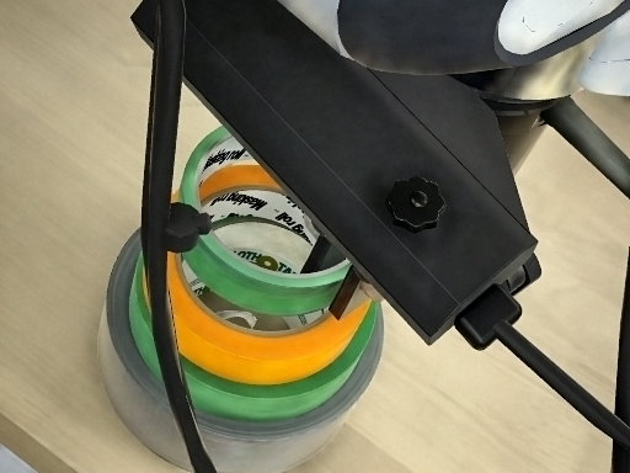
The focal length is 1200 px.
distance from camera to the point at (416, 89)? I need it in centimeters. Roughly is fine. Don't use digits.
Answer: thirty-five centimetres
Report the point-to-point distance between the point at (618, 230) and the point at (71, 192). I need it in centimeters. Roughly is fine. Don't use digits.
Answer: thirty-three centimetres
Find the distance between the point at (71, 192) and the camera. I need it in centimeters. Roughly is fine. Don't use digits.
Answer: sixty-six centimetres
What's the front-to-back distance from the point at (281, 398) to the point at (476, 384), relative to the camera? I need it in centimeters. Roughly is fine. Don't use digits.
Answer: twelve centimetres
